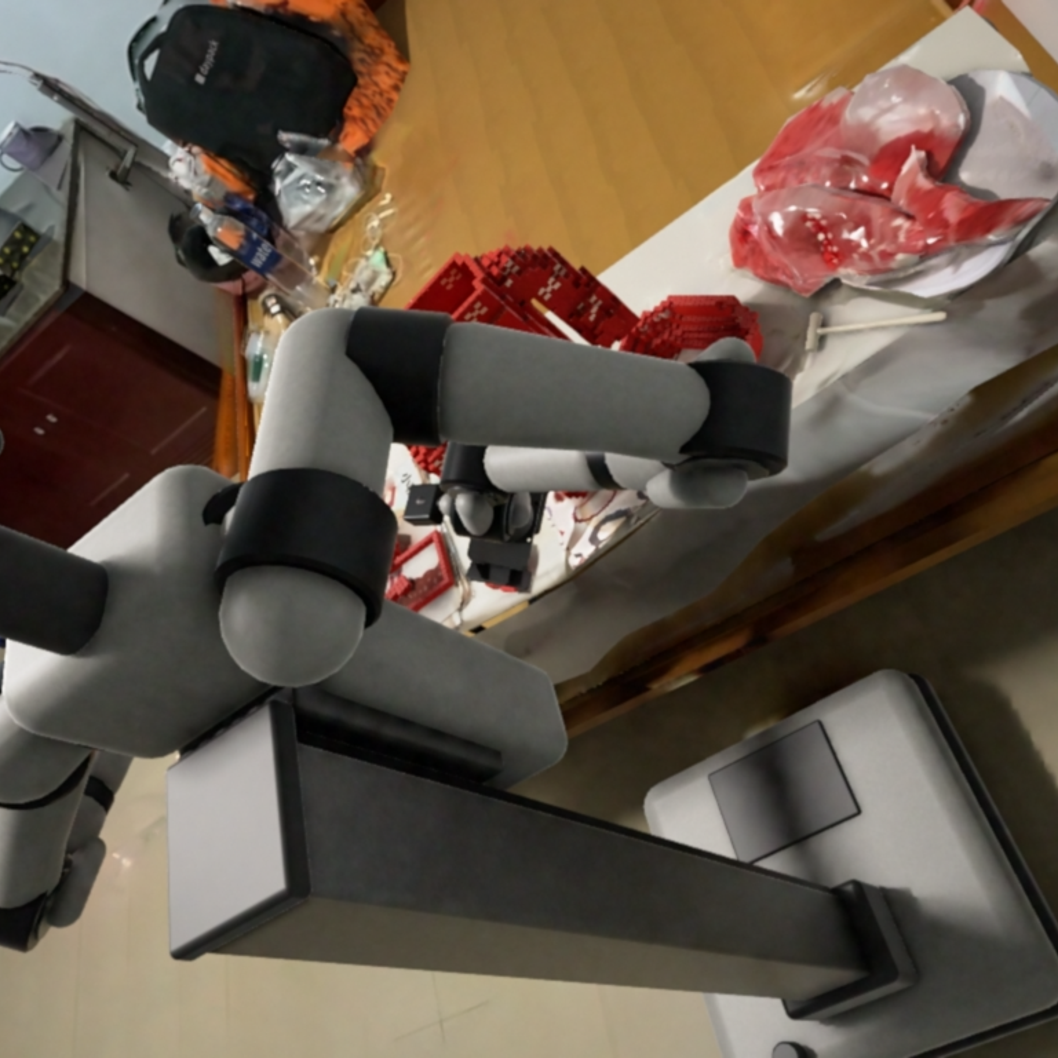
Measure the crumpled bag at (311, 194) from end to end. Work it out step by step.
Actual span ≈ 18.7 cm
Endpoints: (278, 189), (355, 201)
Apparent span = √((355 − 278)² + (201 − 189)²) = 78 px
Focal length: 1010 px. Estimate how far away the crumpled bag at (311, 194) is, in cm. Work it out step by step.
Distance from the camera = focal length × actual span / apparent span = 1010 × 18.7 / 78 = 242.1 cm
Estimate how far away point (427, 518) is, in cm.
105.3
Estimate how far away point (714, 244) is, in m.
1.26
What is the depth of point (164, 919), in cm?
250.9
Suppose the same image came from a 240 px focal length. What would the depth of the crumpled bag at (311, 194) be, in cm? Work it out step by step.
Distance from the camera = focal length × actual span / apparent span = 240 × 18.7 / 78 = 57.5 cm
